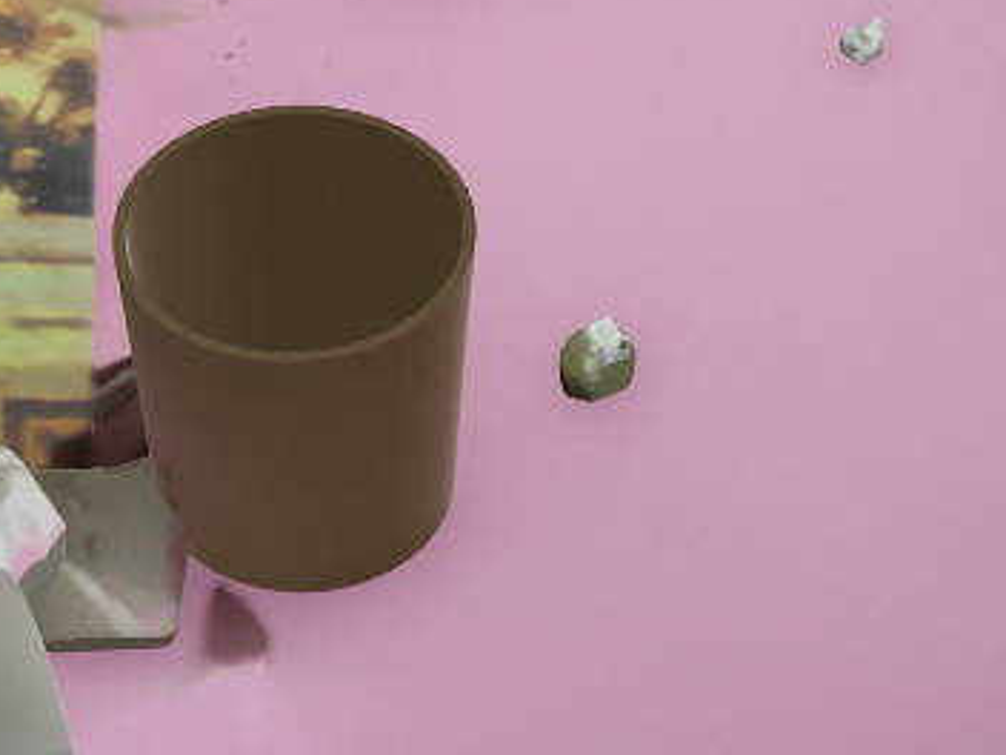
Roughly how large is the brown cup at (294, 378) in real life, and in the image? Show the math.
Actual size ≈ 11.4 cm
Endpoints: (294, 106), (294, 591)
Size in the image = 591 - 106 = 485 px
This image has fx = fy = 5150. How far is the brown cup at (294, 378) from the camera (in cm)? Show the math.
Distance = focal length * actual size / size in the image = 5150 * 11.4 / 485 = 121.1 cm
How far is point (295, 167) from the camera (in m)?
1.22
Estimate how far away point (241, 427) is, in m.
1.17
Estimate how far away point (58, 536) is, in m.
1.19
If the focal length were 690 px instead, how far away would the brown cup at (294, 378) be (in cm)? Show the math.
Distance = focal length * actual size / size in the image = 690 * 11.4 / 485 = 16.2 cm
